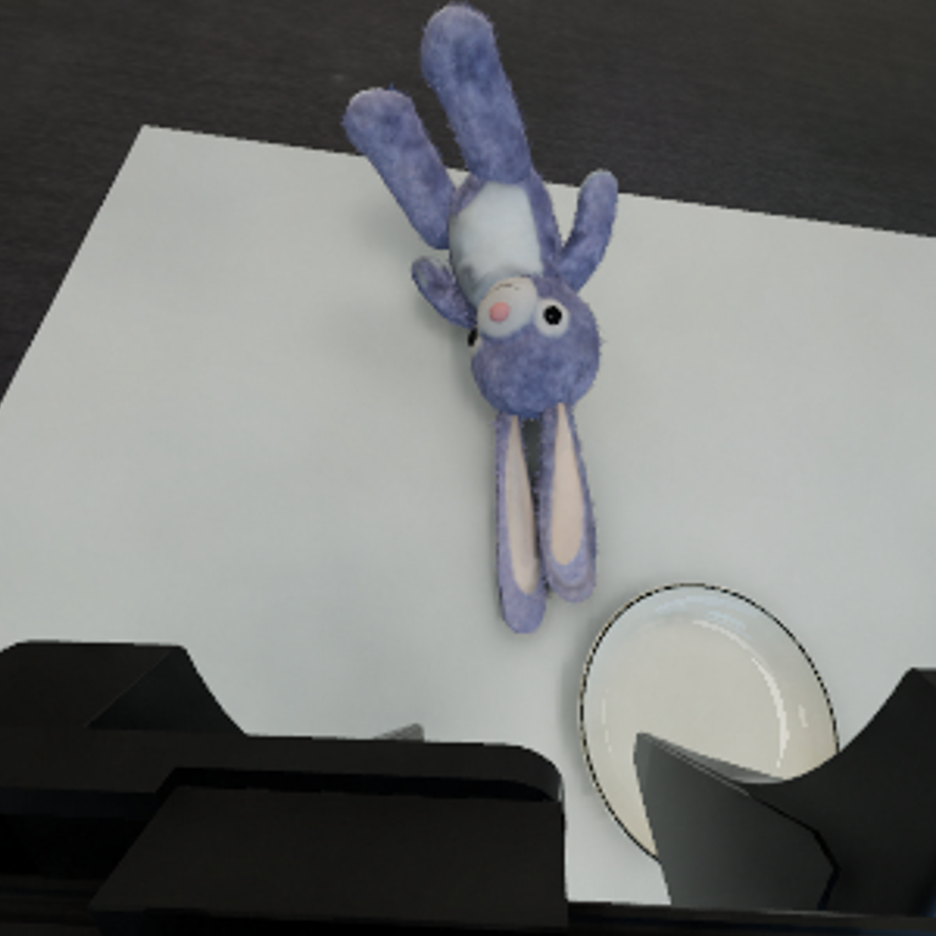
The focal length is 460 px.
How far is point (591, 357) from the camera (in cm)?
35.8
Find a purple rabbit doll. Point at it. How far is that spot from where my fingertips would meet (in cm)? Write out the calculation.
Where the fingertips would meet: at (528, 740), depth ≈ 14.6 cm
Purple rabbit doll: at (538, 294), depth ≈ 34.2 cm
Forward = object depth - fingertip depth = 34.2 - 14.6 = 19.6 cm
Right of the fingertips ≈ 1.3 cm
Down from the fingertips ≈ -22.5 cm
Distance = sqrt(forward^2 + right^2 + down^2) = sqrt(19.6^2 + 1.3^2 + (-22.5)^2) = 29.9 cm
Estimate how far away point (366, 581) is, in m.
0.349
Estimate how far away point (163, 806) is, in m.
0.033
